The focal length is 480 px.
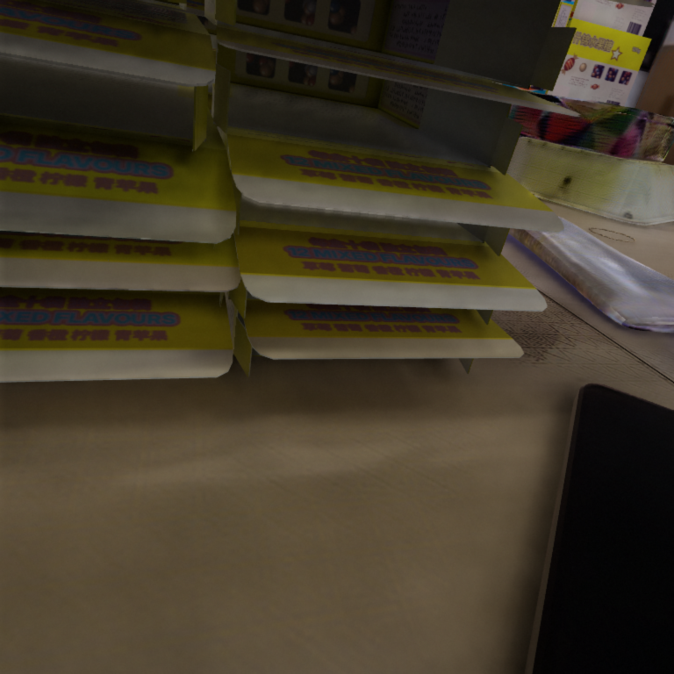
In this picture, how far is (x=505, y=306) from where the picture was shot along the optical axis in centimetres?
14.5

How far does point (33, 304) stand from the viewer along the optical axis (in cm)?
14.5

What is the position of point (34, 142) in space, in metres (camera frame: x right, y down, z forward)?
(-0.077, -0.049, 0.121)

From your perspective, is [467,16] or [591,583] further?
[467,16]

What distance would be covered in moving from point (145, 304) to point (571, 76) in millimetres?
1137

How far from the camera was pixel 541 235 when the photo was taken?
0.41m

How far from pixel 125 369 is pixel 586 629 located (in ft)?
0.41

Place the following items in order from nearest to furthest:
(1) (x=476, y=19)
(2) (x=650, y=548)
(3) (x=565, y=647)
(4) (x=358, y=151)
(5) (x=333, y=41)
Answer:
(3) (x=565, y=647), (2) (x=650, y=548), (4) (x=358, y=151), (1) (x=476, y=19), (5) (x=333, y=41)

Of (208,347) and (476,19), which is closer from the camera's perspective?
(208,347)

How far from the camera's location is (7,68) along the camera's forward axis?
17.2 cm

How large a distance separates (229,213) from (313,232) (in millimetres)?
42

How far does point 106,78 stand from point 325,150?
0.12m

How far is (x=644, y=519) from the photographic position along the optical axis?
133 millimetres

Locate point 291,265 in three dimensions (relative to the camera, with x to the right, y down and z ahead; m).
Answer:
(-0.013, -0.021, 0.139)

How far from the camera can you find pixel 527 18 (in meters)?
0.15

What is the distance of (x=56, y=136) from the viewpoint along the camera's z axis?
125 millimetres

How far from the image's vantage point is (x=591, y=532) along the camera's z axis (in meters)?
0.12
